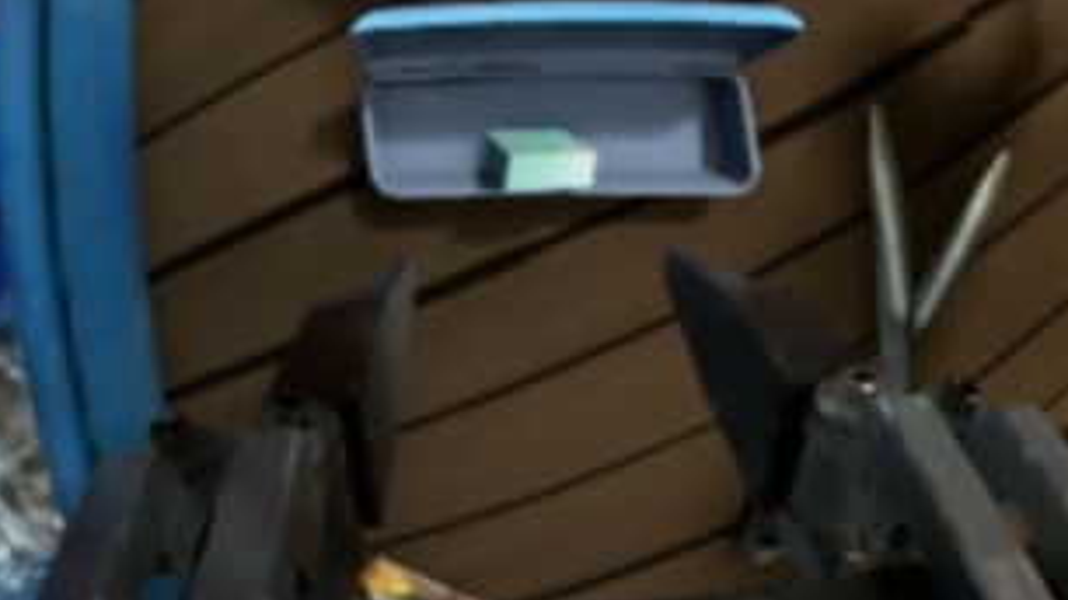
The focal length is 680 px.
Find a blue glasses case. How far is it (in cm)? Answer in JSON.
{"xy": [657, 134], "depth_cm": 27.6}
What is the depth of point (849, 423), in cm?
6.4
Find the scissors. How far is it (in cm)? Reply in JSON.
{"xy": [891, 221], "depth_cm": 28.3}
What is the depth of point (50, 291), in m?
0.17
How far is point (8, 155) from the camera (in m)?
0.16
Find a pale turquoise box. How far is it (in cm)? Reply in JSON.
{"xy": [521, 165], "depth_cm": 23.5}
